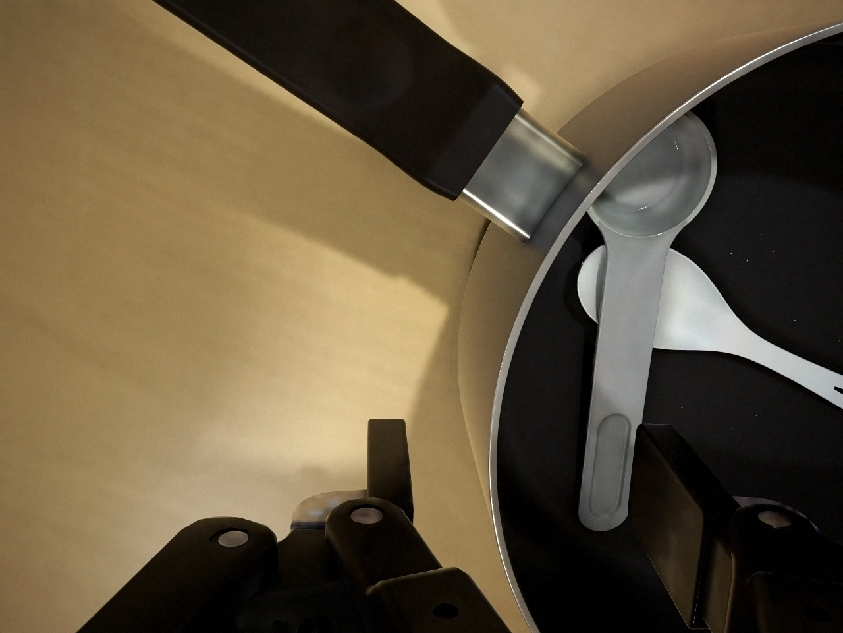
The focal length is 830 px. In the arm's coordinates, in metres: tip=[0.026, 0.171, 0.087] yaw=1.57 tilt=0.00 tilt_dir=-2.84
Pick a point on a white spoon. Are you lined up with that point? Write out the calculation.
White spoon: at (678, 321)
Going straight down, the gripper lands at: (486, 379)
Error right in the image ≈ 0.072 m
Error up in the image ≈ 0.001 m
Image right, in the arm's axes = (cos(yaw), sin(yaw)) = (cos(1.57), sin(1.57)) = (0.001, 1.000)
Image up, in the arm's axes = (-sin(yaw), cos(yaw)) = (-1.000, 0.001)
Move = error right * image right + error up * image up = 0.072 * (0.001, 1.000) + 0.001 * (-1.000, 0.001) = (-0.001, 0.072) m
Goal = tip + move = (0.026, 0.171) + (-0.001, 0.072) = (0.025, 0.243) m
Distance to move = sqrt((-0.001)^2 + 0.072^2) = 0.072 m
Lined up (within 0.02 m)? 0.072 >= 0.02, so no
